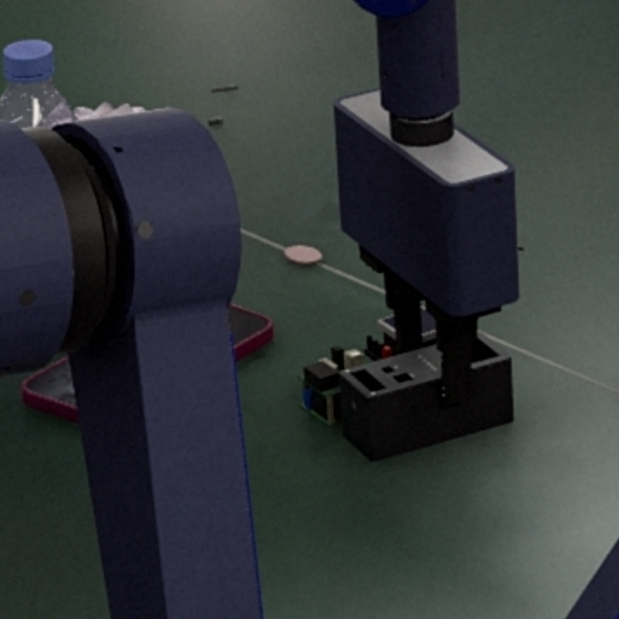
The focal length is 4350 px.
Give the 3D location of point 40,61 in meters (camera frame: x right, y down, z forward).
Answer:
(-0.164, -0.151, 2.651)

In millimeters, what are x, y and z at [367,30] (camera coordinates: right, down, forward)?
(42, -203, 3154)

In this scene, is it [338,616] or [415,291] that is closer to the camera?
[338,616]

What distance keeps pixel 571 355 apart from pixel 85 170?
1.130 metres

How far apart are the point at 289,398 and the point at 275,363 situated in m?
0.048

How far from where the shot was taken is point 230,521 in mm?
1607

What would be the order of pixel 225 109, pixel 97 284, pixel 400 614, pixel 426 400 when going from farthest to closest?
pixel 225 109 > pixel 426 400 > pixel 400 614 > pixel 97 284

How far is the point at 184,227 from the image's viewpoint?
157.9cm

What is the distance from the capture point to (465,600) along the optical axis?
95.27 inches

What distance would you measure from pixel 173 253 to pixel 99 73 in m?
1.544

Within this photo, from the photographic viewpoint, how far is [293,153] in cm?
297.0

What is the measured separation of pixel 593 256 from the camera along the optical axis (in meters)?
2.799

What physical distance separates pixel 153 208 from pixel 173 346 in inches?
2.13

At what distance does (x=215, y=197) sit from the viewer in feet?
5.207

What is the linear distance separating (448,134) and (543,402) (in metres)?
0.206

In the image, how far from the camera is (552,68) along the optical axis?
307.3 centimetres

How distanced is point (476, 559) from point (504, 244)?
0.591 feet

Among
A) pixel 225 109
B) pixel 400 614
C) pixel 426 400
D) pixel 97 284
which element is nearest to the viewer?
pixel 97 284

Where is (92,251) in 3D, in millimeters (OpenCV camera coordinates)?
(-78, -21, 1560)

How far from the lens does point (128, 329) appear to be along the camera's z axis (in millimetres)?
1587

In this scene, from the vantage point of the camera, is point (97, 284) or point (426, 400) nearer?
point (97, 284)

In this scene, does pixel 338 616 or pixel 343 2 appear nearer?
pixel 338 616

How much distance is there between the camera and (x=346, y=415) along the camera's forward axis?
8.485ft
